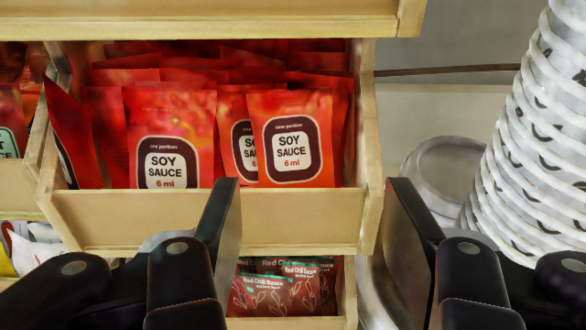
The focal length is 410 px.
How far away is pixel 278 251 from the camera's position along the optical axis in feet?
0.743

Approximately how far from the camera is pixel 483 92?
0.398 m

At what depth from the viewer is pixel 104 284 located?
7.8 cm

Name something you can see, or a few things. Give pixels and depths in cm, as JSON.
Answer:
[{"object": "soy sachet", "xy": [304, 146], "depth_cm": 21.1}, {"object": "chili sachet", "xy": [262, 291], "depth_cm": 28.7}]

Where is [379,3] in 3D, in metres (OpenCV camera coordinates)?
(0.028, -0.052, 0.134)

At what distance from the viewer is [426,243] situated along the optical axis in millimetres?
91

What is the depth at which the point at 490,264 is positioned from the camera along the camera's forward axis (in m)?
0.080

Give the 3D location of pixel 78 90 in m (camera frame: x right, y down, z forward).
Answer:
(-0.116, -0.040, 0.222)

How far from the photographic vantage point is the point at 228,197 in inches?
4.40

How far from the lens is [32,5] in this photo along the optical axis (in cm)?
13.4

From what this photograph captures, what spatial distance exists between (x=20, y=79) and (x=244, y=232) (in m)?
0.176

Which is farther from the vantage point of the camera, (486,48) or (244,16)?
(486,48)

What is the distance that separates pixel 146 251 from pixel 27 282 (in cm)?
2.4

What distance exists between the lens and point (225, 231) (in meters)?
0.101

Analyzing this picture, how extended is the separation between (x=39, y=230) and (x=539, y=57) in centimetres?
32.4

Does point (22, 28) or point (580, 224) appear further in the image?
point (580, 224)

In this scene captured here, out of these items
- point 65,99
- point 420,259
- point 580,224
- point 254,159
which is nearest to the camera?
point 420,259

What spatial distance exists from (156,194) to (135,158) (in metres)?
0.025
